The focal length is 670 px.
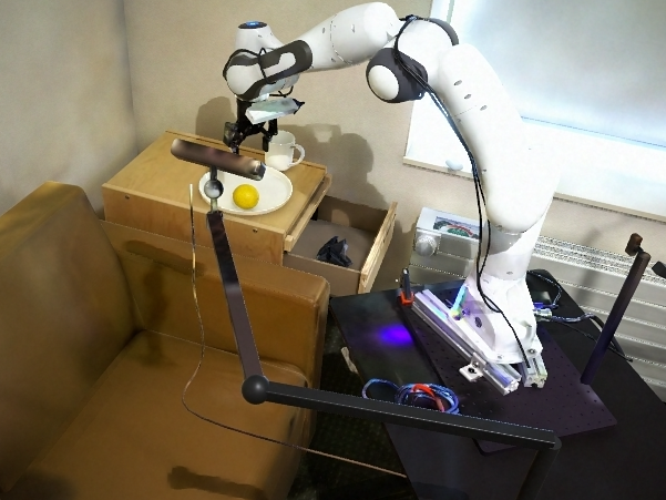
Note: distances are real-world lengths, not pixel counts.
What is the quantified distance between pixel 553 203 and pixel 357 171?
24.41 inches

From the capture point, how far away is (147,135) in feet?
7.746

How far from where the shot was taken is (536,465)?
88.1 cm

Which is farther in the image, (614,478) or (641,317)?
(641,317)

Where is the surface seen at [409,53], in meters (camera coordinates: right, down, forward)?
(0.139, -0.357, 1.230)

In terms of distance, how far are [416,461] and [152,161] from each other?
48.64 inches

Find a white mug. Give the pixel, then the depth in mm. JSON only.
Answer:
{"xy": [283, 141], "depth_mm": 2063}

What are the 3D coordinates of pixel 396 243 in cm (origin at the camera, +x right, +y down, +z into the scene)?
(21.6, -2.3, 230.7)

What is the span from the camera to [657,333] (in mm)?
2059

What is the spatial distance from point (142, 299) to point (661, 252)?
1.531m

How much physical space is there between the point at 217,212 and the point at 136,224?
2.755 feet

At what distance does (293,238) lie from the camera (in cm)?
181.7

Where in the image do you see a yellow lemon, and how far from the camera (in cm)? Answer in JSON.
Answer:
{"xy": [242, 196], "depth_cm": 181.5}

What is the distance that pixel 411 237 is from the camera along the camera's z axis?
2277 mm

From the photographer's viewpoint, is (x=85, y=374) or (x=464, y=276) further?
(x=464, y=276)

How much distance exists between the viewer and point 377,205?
2246mm

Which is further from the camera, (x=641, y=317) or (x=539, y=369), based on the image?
(x=641, y=317)

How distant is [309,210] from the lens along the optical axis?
6.423 ft

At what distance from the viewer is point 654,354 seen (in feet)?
6.901
